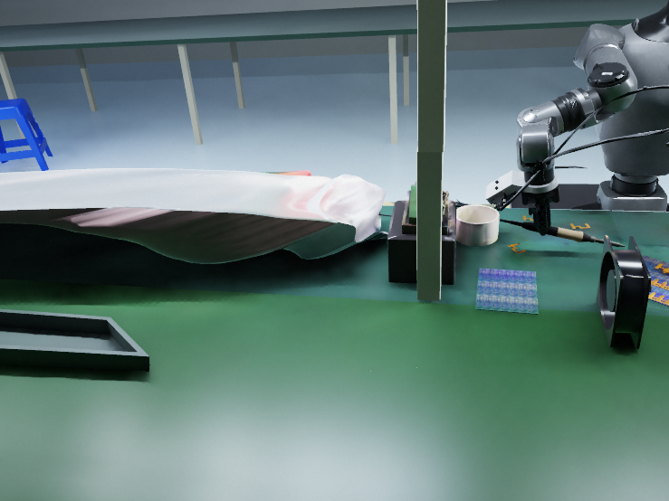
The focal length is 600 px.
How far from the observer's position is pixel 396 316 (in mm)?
977

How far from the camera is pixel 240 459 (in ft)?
2.400

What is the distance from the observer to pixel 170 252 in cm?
108.6

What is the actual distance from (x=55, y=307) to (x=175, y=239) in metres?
0.249

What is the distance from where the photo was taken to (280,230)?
3.445 feet

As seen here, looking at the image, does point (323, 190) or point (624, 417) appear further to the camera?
point (323, 190)

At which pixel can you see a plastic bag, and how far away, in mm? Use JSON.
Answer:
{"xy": [352, 228], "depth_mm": 1071}

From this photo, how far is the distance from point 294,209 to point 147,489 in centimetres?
54.7

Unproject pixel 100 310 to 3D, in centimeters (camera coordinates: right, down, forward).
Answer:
(-40.9, 10.5, 105.3)

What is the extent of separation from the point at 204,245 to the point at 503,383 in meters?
0.552

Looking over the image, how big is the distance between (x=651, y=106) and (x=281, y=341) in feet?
2.752

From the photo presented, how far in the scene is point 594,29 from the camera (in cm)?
112.9

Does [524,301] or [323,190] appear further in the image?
[323,190]

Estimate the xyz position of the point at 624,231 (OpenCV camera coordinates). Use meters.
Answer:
(0.562, -0.036, 1.174)

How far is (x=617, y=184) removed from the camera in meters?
1.341

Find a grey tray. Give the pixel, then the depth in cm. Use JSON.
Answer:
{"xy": [52, 343], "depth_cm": 96.5}

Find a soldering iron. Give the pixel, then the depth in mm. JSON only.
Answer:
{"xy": [568, 232], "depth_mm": 1088}

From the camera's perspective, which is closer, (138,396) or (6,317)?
(138,396)

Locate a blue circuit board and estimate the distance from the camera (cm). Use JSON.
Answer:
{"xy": [521, 288], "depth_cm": 102.1}

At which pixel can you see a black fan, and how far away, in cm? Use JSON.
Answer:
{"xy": [618, 300], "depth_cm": 82.5}

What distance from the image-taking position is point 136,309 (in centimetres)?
104.8

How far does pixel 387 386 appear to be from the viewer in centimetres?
82.9
